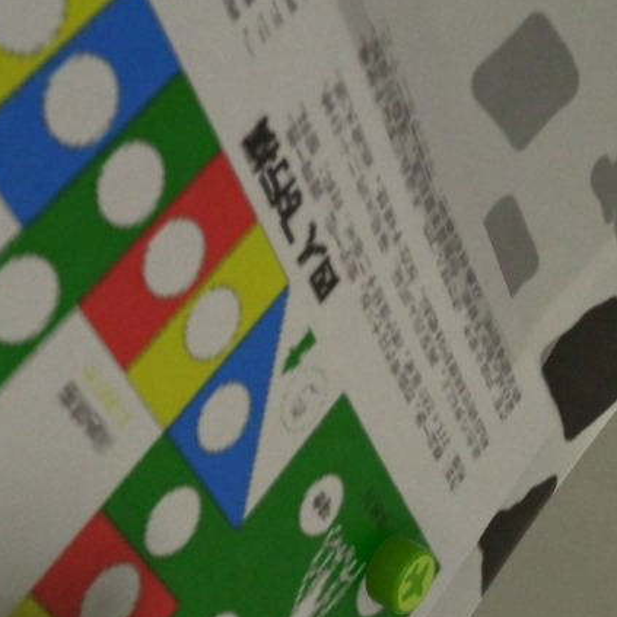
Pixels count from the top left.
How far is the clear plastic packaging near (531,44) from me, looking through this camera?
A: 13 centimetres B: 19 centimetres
B
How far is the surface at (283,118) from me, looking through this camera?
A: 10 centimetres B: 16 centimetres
B
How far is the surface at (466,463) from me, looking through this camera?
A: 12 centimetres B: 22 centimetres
B
